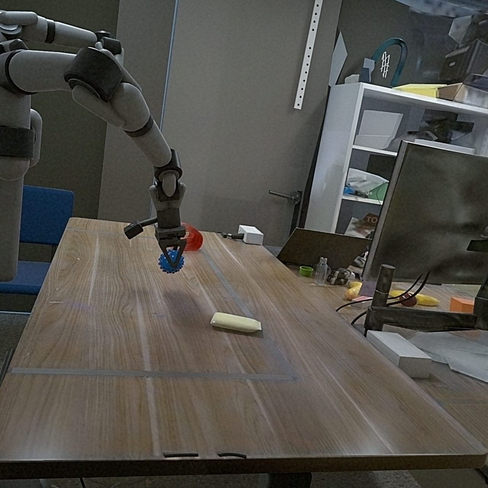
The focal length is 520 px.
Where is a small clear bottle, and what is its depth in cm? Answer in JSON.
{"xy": [321, 264], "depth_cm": 173.8}
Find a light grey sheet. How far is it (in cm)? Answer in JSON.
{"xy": [469, 363], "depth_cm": 125.9}
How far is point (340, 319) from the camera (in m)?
1.324
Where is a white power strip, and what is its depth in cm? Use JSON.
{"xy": [252, 239], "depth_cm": 203.4}
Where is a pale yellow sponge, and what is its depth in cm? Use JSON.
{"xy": [246, 324], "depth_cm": 113.1}
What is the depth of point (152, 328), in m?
1.072
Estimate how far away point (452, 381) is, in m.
1.149
